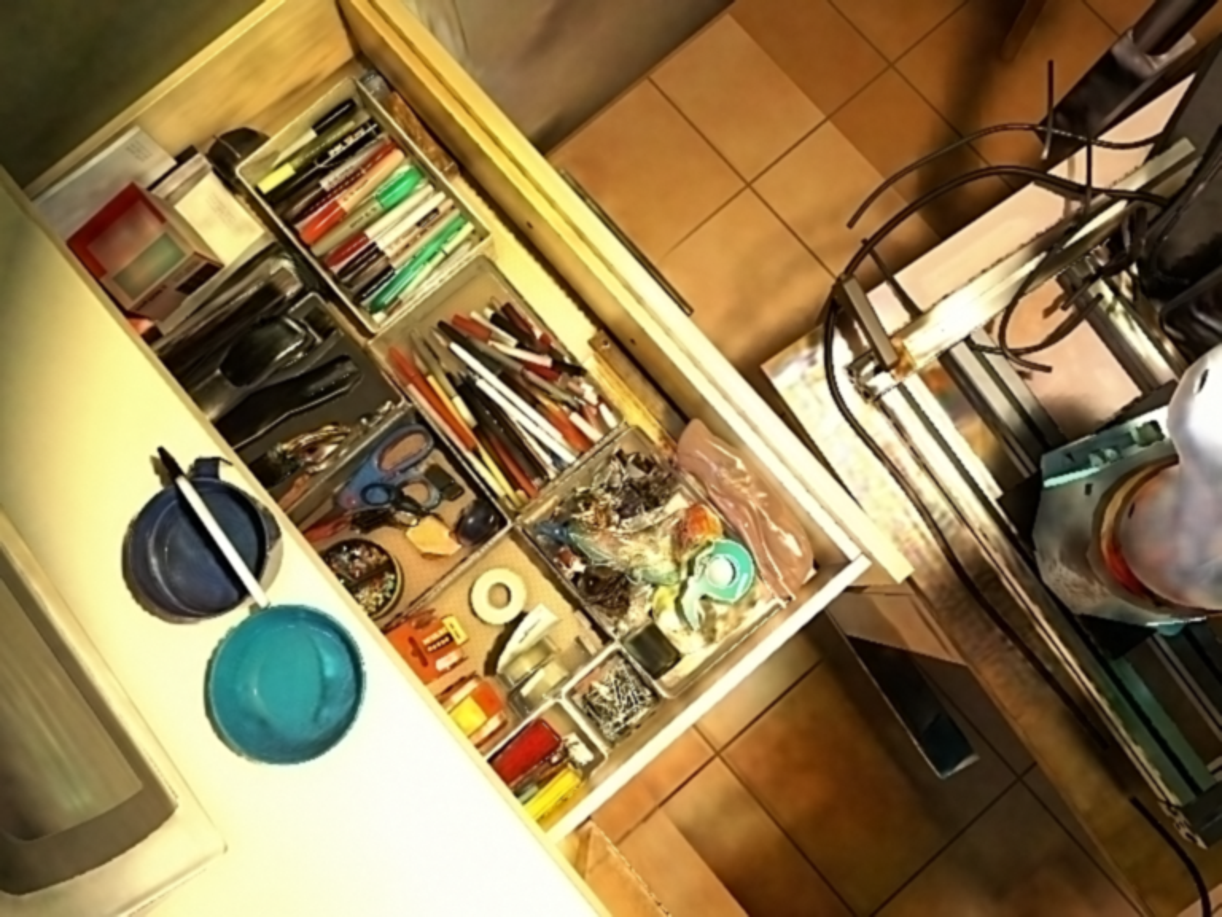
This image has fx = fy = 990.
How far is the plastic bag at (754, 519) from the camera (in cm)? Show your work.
True size ≈ 17.8 cm
Edge pixels: (684, 429), (803, 581)
Size in the image = sqrt((803 - 684)^2 + (581 - 429)^2) = 193 px
Distance = focal length * true size / size in the image = 990 * 17.8 / 193 = 91.3 cm
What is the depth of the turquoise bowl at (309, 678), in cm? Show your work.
True size ≈ 11.5 cm
Edge pixels: (230, 741), (344, 627)
Size in the image = sqrt((344 - 230)^2 + (741 - 627)^2) = 161 px
Distance = focal length * true size / size in the image = 990 * 11.5 / 161 = 70.7 cm
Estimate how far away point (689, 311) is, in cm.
95.7
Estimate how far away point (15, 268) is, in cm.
83.1
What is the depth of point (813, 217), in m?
1.797
